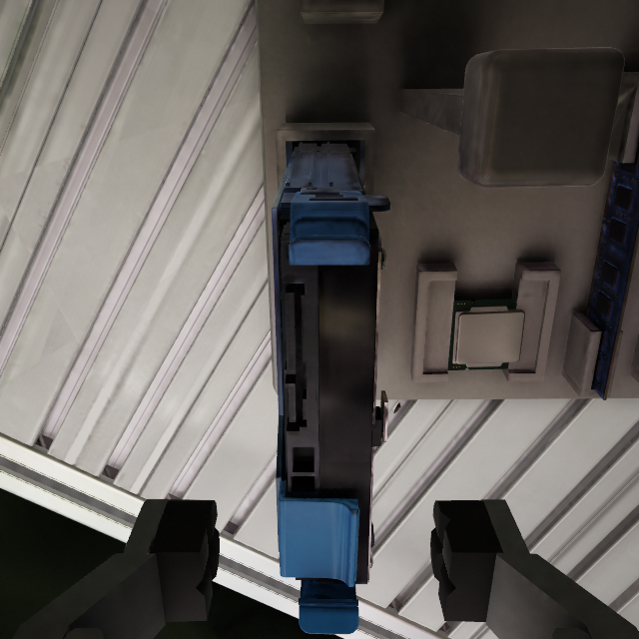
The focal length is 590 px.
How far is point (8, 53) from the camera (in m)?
0.25
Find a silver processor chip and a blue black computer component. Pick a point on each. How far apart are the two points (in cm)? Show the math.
Silver processor chip: at (482, 339), depth ~ 28.4 cm
Blue black computer component: at (330, 521), depth ~ 15.2 cm
Offset across the image ~ 8.7 cm
Depth offset = 28.4 - 15.2 = 13.2 cm
Straight-line distance = sqrt(offset across the image**2 + depth offset**2) = sqrt(8.7**2 + 13.2**2) = 15.8 cm
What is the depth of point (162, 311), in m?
0.30
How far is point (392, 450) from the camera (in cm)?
33.2
